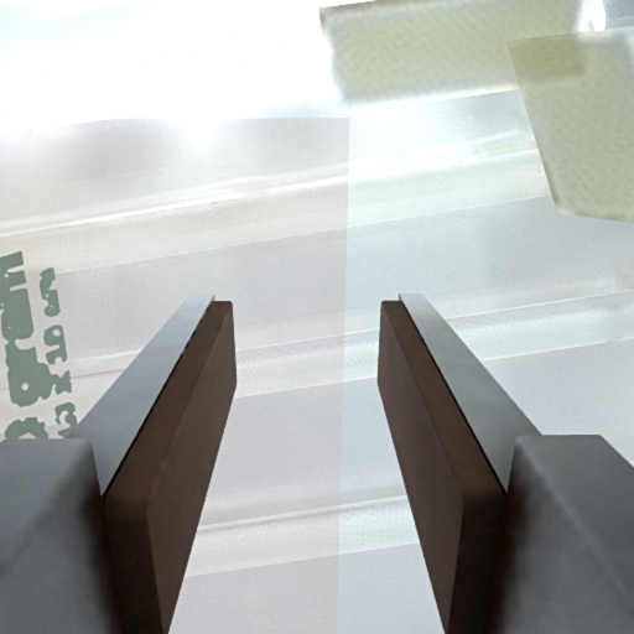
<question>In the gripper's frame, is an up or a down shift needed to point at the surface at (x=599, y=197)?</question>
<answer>Up.</answer>
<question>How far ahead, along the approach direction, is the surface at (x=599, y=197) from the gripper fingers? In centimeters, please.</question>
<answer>About 3.1 centimeters.</answer>
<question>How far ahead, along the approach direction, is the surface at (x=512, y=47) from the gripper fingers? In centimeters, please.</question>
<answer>About 5.0 centimeters.</answer>
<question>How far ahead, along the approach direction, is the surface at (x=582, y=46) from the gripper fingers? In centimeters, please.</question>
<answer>About 4.9 centimeters.</answer>
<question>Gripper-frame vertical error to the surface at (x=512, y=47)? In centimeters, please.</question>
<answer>4.9 centimeters up.</answer>
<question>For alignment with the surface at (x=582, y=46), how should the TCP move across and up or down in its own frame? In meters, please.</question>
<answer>0.061 meters to the right, 0.050 meters up.</answer>
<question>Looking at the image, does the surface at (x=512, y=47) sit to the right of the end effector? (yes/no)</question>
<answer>Yes.</answer>
